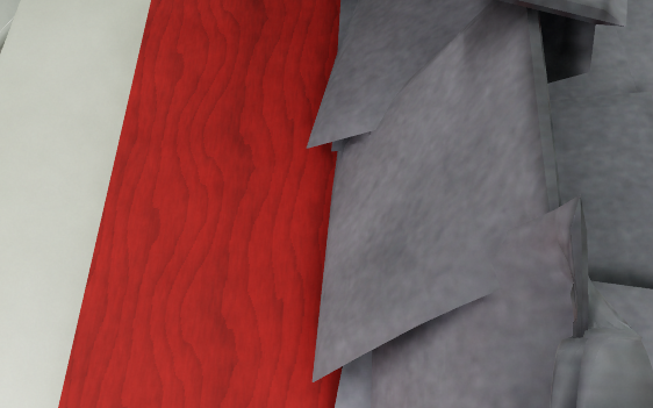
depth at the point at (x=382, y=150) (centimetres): 20.8
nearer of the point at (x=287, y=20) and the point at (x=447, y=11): point at (x=447, y=11)
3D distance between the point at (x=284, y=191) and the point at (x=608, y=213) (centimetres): 9.6
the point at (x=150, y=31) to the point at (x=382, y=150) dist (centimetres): 11.9
